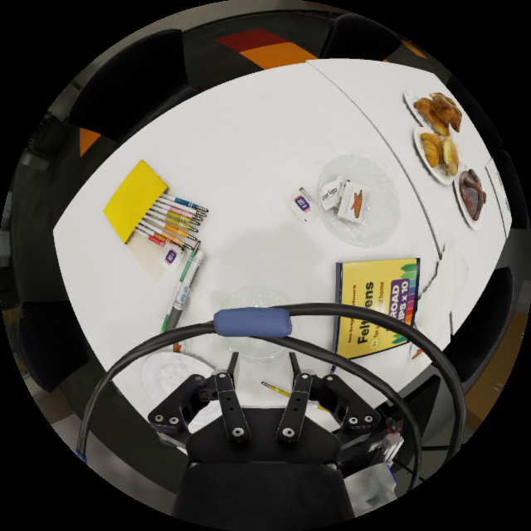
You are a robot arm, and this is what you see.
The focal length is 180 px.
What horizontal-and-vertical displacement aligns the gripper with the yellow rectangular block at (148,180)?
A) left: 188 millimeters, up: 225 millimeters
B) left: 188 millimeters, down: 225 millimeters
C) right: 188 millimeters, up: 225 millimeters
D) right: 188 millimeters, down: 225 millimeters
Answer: A
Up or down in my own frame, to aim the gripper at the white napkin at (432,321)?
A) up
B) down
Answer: B
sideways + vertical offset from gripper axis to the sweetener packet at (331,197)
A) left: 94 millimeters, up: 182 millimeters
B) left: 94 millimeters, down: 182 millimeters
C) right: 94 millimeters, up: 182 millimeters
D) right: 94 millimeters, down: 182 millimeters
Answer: C
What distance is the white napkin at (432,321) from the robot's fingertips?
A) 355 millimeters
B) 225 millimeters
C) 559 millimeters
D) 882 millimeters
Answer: A
